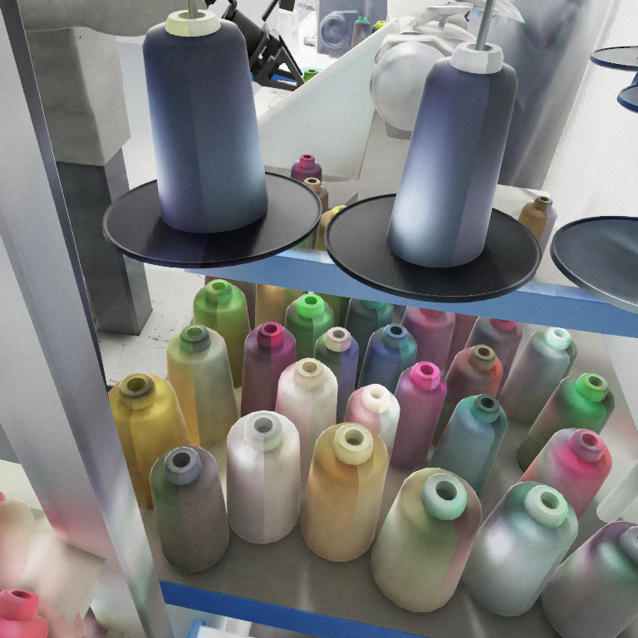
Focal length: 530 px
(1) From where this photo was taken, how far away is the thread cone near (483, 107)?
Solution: It's 0.265 m away.
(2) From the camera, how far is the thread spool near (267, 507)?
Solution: Around 0.438 m.
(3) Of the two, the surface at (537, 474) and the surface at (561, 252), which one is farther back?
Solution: The surface at (537, 474) is the more distant one.
